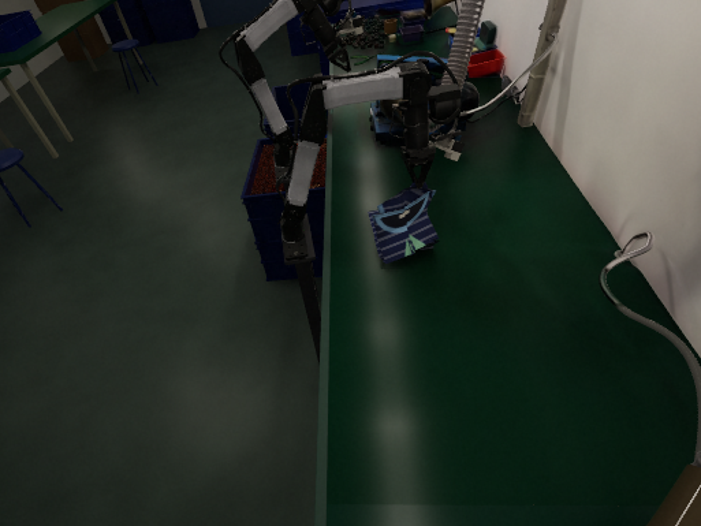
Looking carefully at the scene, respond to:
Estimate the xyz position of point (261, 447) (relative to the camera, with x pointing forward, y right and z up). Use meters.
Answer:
(1.520, -0.365, -0.753)

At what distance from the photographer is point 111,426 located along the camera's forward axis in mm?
1615

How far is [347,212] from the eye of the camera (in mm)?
1344

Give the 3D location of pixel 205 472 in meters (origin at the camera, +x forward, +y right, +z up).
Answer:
(1.457, -0.579, -0.834)

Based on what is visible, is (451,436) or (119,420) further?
(119,420)

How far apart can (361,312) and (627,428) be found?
23.05 inches

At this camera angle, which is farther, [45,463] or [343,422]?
[45,463]

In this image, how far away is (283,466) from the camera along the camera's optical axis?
57.53 inches

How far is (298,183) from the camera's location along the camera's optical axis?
3.611 ft

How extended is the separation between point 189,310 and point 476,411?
1.718 metres

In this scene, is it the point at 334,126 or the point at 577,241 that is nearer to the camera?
the point at 577,241

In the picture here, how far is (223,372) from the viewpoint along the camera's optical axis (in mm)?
1791

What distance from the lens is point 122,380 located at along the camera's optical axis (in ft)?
5.868

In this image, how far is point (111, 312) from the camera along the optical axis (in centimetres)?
212.5

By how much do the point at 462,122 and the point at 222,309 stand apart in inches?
56.83

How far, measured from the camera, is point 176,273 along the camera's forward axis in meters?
2.318

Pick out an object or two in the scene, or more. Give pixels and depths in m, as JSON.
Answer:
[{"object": "grey ribbed extraction duct", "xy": [463, 55], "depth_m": 1.368}]

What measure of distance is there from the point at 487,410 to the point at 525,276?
0.409m
